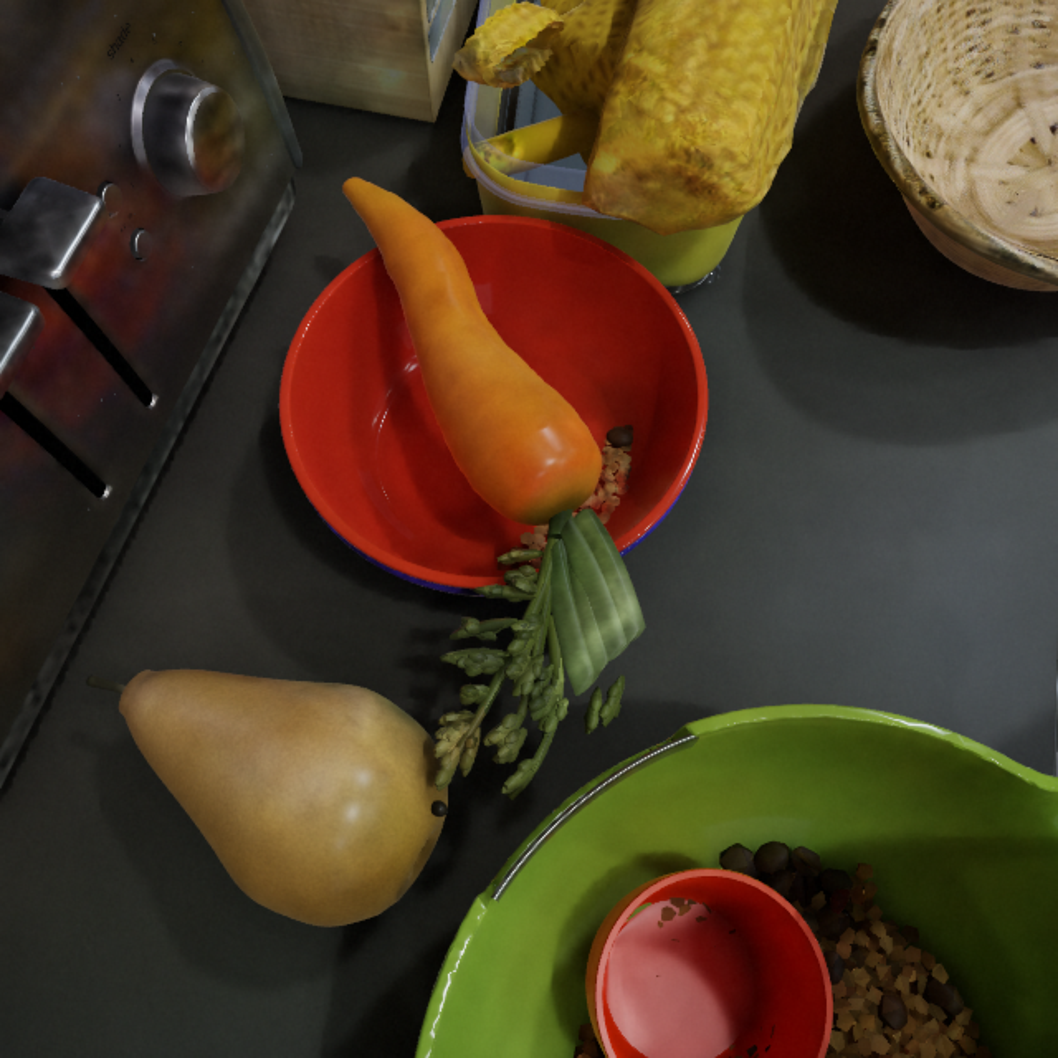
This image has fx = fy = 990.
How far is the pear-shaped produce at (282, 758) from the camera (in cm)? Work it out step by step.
Actual size ≈ 6.1 cm
Edge pixels: (195, 824), (374, 691)
Size in the image = sqrt((374 - 195)^2 + (824 - 691)^2) = 223 px
Distance from the camera = focal length * actual size / size in the image = 990 * 6.1 / 223 = 27.1 cm
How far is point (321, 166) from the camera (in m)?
0.430
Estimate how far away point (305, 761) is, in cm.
26.4
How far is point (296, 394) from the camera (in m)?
0.329
